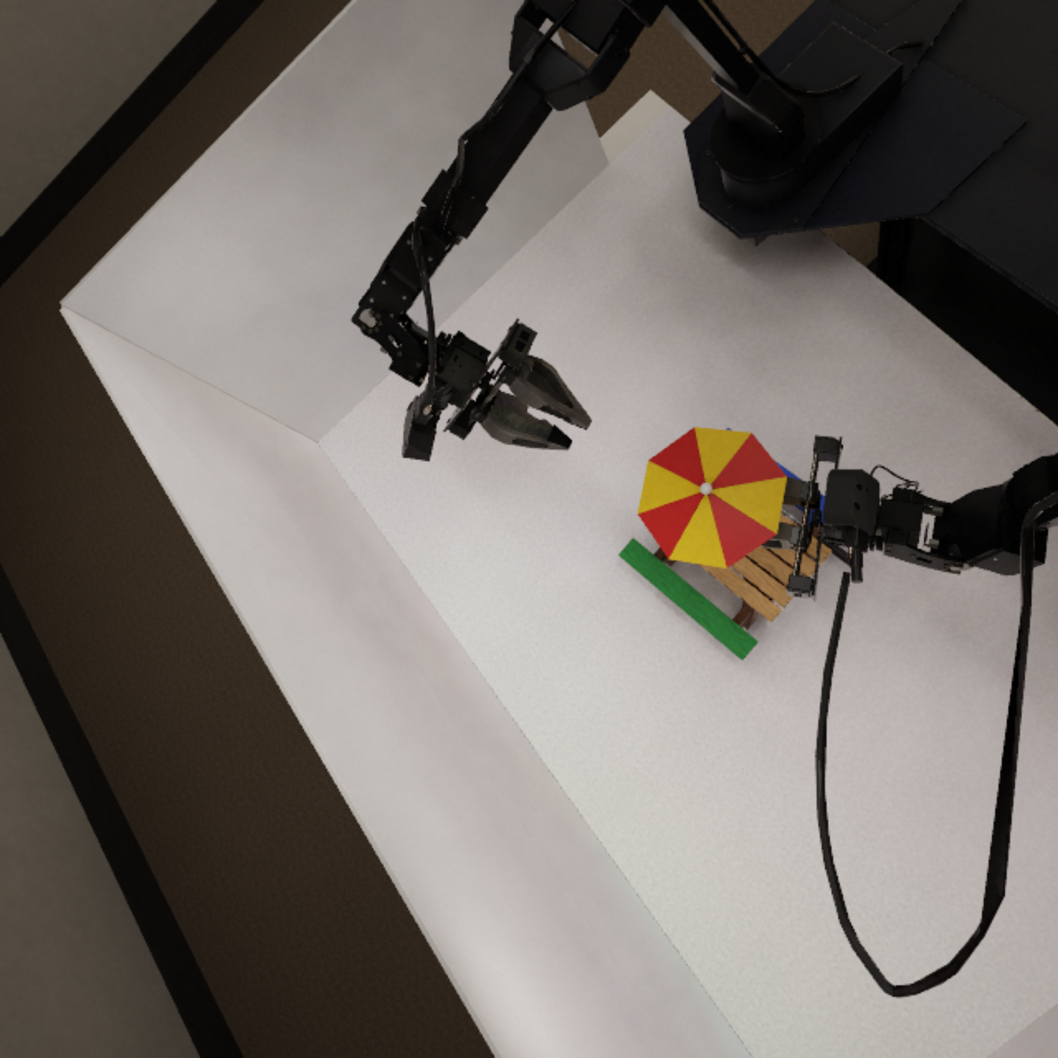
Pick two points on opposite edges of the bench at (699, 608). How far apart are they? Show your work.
Real size ≈ 18.9 cm
Endpoints: (624, 546), (750, 651)
Apparent size = √((750 − 624)² + (651 − 546)²) = 164 px
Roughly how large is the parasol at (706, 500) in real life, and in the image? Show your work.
Real size ≈ 12.9 cm
Endpoints: (654, 538), (770, 456)
Apparent size = √((770 − 654)² + (538 − 456)²) = 142 px
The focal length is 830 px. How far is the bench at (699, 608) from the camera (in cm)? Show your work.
Depth = focal length × real size / apparent size = 830 × 18.9 / 164 = 95.7 cm
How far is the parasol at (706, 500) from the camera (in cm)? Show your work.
Depth = focal length × real size / apparent size = 830 × 12.9 / 142 = 75.4 cm
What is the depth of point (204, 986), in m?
1.937
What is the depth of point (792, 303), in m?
1.058
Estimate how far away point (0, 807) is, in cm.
187.8
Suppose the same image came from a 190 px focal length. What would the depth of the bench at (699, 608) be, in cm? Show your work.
Depth = focal length × real size / apparent size = 190 × 18.9 / 164 = 21.9 cm
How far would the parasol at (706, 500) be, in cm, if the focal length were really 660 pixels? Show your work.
Depth = focal length × real size / apparent size = 660 × 12.9 / 142 = 60.0 cm
